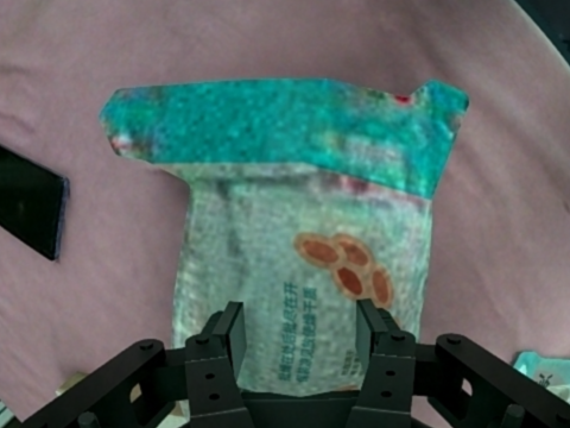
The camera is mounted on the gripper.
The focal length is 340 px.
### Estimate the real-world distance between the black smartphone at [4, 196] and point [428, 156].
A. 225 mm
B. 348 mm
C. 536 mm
B.

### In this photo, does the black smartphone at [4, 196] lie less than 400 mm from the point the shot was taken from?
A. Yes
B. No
A.

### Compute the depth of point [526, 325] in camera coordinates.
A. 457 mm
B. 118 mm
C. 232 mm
C.

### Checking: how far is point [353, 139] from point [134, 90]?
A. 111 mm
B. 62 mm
A.

